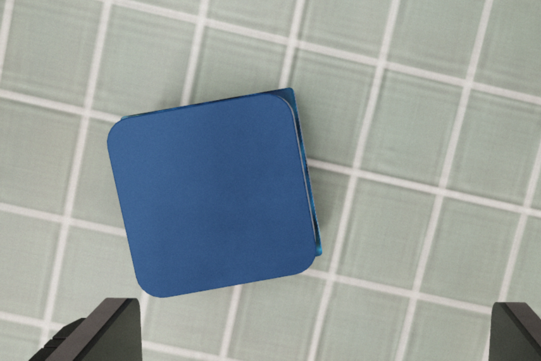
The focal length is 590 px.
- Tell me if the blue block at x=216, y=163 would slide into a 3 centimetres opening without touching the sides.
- No
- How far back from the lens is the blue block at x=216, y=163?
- 19.2 centimetres or so.
